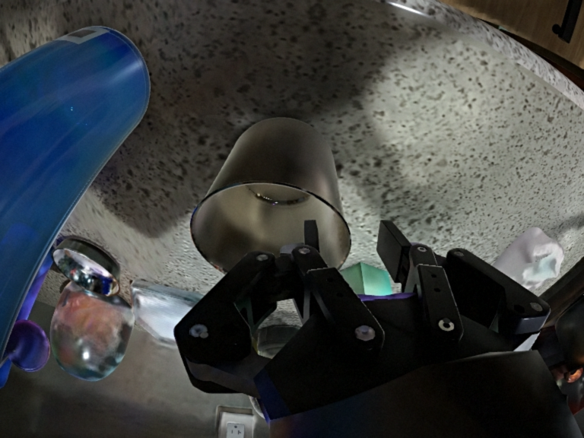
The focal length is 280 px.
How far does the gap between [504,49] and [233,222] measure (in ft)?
0.80

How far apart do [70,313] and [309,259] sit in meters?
0.43

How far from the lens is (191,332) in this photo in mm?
75

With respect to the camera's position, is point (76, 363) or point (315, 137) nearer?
point (315, 137)

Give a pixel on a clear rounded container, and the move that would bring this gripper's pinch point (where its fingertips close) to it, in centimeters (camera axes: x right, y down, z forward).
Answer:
[96, 338], offset (-33.3, 17.5, 16.1)

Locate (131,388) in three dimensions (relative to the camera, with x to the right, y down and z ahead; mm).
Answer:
(-339, 356, 447)

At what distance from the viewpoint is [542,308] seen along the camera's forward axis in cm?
7.3

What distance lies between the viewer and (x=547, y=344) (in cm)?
50.2

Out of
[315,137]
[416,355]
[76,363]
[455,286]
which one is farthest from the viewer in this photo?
[76,363]

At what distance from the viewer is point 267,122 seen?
0.591 ft

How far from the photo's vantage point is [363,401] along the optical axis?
39 millimetres

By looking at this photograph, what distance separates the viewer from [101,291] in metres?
0.35

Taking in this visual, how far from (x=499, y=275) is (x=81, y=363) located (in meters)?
0.50

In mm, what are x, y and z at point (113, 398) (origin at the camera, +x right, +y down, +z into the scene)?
(-375, 377, 421)

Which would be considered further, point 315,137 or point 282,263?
point 315,137

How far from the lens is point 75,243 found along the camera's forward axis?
0.28 metres

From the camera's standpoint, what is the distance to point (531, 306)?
2.95 inches

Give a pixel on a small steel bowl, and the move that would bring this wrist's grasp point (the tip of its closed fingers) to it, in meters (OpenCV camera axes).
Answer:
(95, 278), offset (-0.338, 0.083, 0.184)

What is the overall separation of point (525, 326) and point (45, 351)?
0.40m
